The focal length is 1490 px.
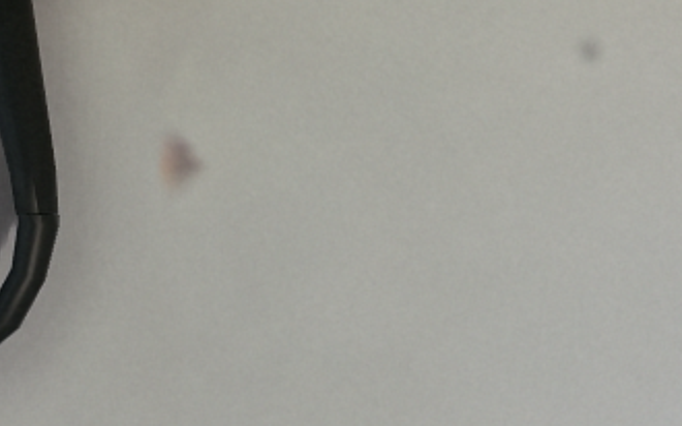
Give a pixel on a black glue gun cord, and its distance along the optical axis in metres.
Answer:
[34,185], 0.171 metres

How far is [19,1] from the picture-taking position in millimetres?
175

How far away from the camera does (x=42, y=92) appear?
6.86 inches

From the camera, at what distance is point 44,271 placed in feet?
0.565

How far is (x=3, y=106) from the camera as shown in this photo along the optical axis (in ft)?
0.565

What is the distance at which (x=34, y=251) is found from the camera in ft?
0.560

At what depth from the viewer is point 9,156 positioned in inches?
6.77
